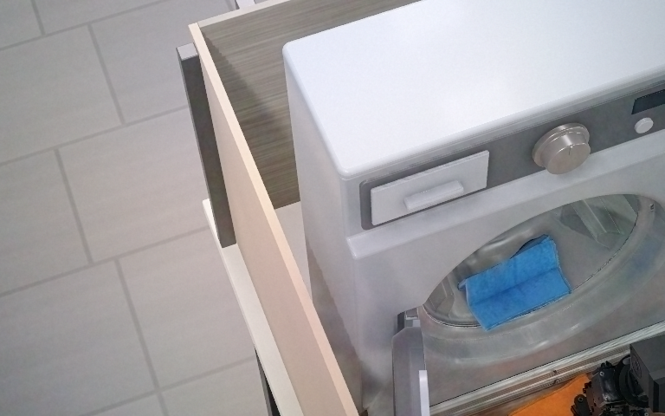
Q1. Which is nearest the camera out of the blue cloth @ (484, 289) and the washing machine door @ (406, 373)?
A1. The washing machine door is closer.

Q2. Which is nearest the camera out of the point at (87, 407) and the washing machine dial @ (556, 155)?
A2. The washing machine dial @ (556, 155) is closer.

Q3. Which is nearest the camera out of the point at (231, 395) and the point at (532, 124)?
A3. The point at (532, 124) is closer.

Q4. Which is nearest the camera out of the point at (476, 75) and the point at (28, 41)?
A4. The point at (476, 75) is closer.

